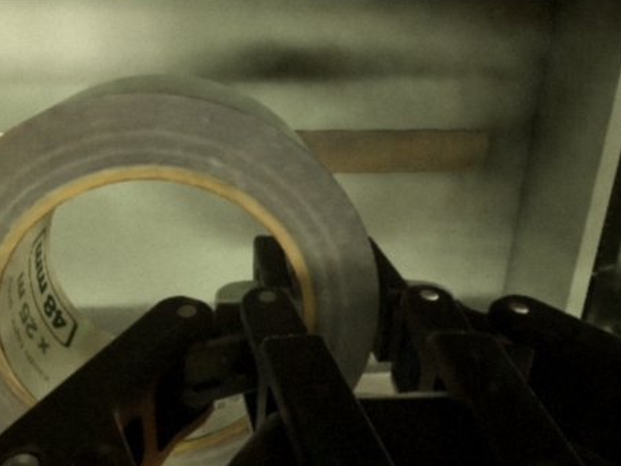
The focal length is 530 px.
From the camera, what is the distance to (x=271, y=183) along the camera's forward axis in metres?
0.122

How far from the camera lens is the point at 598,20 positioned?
277mm

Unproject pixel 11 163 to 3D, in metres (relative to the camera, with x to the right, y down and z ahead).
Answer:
(-0.065, -0.015, 0.109)

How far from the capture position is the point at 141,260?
1.055 ft

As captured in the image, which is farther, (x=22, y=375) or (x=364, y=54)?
(x=364, y=54)

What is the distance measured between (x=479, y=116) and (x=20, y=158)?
27.5 centimetres

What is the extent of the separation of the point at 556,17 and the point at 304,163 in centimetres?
25.2

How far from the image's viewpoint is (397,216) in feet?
1.119

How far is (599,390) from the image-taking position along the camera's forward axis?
11.4 centimetres

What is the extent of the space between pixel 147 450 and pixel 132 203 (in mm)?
228

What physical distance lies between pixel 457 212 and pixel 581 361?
23.8 centimetres

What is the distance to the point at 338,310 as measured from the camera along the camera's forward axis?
138mm

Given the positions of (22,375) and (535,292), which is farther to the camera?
(535,292)

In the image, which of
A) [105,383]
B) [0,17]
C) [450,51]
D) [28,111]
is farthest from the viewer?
[450,51]

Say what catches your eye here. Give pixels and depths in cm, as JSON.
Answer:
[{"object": "flat strip", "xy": [331, 143], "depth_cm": 31.2}, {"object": "grey tape roll", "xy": [140, 129], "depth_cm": 11.1}]

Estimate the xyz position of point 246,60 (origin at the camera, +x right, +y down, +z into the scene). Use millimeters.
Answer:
(-36, -96, 287)

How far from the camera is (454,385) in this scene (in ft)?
0.313

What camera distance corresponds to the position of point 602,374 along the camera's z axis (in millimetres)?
113
